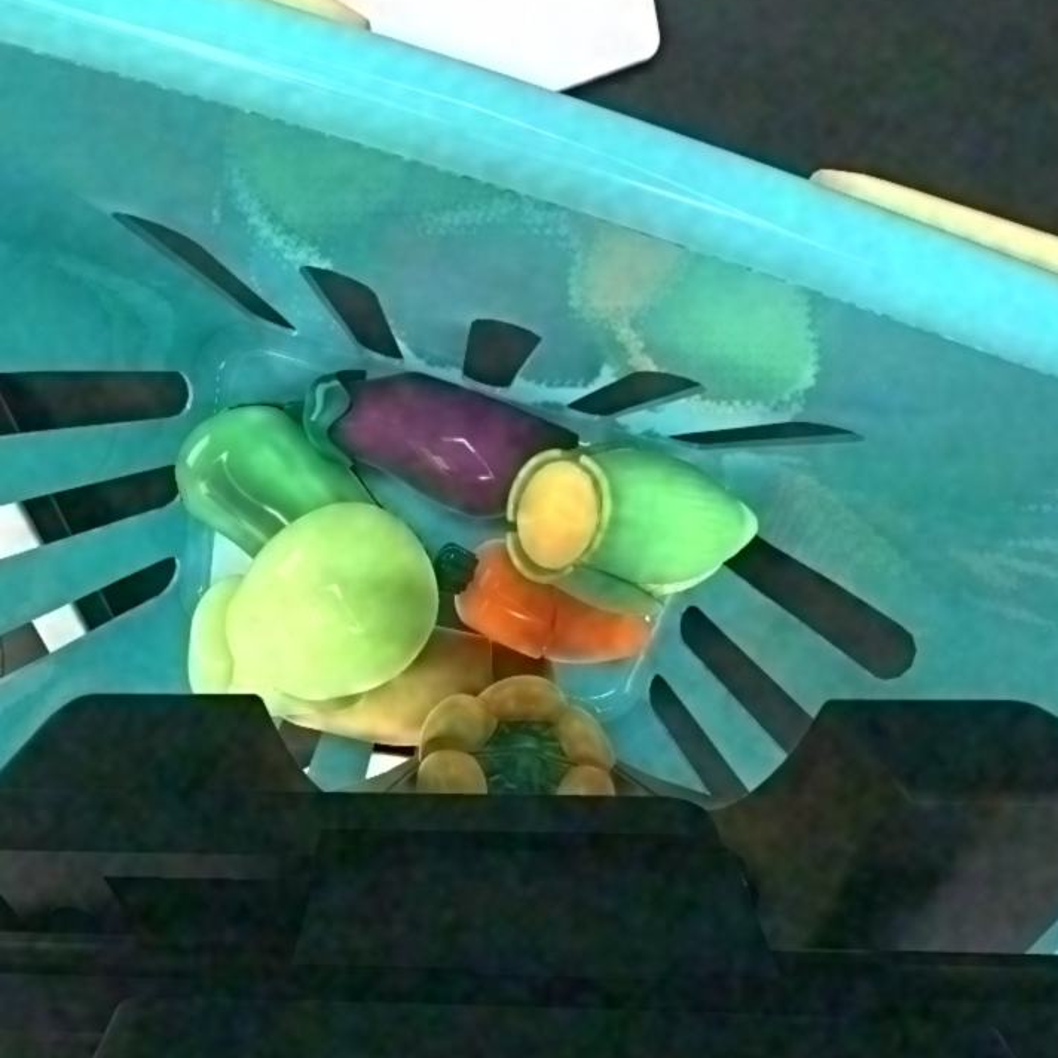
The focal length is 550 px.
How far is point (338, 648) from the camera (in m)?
0.117
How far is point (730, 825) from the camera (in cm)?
7.1
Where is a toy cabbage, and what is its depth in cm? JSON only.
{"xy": [312, 626], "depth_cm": 11.4}
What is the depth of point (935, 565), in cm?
11.6
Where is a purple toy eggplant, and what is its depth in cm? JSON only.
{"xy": [427, 448], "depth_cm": 14.4}
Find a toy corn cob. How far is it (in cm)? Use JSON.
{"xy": [669, 497], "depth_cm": 13.1}
